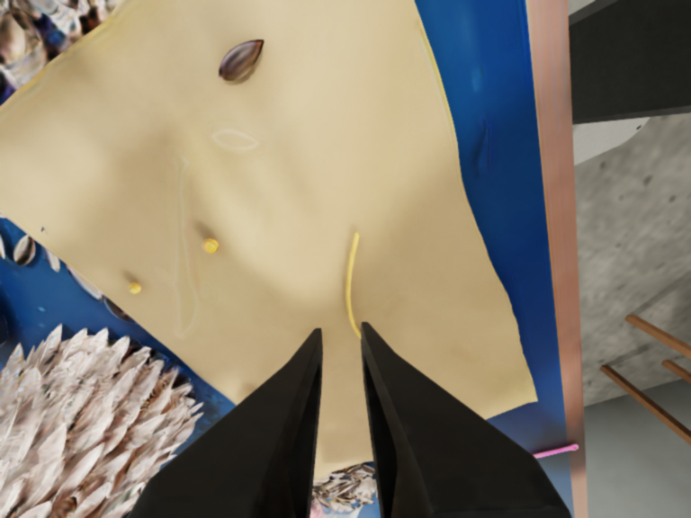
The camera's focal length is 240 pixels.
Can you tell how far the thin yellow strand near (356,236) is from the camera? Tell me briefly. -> Roughly 12.2 cm from the viewpoint.
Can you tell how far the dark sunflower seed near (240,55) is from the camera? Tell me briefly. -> Roughly 9.0 cm from the viewpoint.
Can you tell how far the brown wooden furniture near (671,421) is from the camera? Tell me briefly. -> Roughly 112.3 cm from the viewpoint.
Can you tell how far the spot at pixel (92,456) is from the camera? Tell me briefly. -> Roughly 11.3 cm from the viewpoint.
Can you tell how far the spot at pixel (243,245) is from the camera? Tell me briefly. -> Roughly 12.6 cm from the viewpoint.
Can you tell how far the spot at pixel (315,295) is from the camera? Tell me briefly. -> Roughly 14.0 cm from the viewpoint.
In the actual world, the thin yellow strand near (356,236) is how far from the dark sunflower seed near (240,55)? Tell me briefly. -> About 8.5 cm, straight-line.
